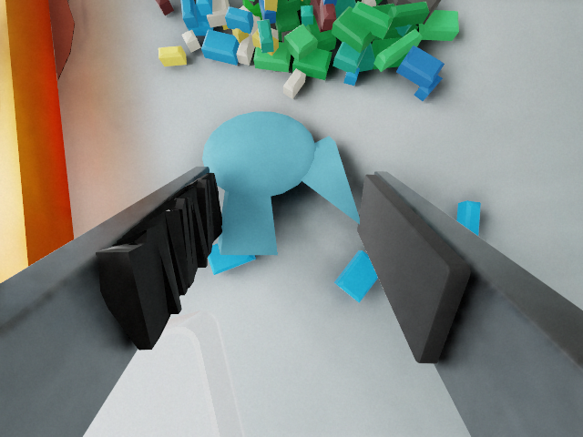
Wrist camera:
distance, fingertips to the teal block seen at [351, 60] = 2.1 inches
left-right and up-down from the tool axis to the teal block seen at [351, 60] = Right: 0.8 inches / up: 1.6 inches
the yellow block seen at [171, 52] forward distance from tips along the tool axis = 1.3 inches
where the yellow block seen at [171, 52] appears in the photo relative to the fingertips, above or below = Above
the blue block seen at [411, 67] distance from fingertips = 2.4 inches
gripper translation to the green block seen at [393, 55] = Right: 1.4 inches / up: 1.7 inches / forward: 1.1 inches
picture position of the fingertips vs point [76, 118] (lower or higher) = Lower
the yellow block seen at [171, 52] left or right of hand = Left
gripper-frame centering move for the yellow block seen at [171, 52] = Left: 1.7 inches / up: 1.7 inches
